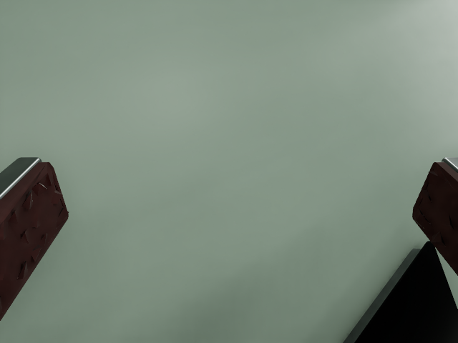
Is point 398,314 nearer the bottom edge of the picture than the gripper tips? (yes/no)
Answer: yes
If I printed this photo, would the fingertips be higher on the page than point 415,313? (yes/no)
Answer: yes
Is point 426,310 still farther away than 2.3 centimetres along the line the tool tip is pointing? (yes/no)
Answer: yes
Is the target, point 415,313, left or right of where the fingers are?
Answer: right
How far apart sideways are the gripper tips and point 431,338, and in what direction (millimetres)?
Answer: right: 121
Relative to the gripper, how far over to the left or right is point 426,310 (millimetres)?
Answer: right: 119
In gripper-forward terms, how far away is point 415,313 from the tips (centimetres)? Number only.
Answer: 5.2
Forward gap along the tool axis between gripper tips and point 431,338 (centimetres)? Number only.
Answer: 4.6
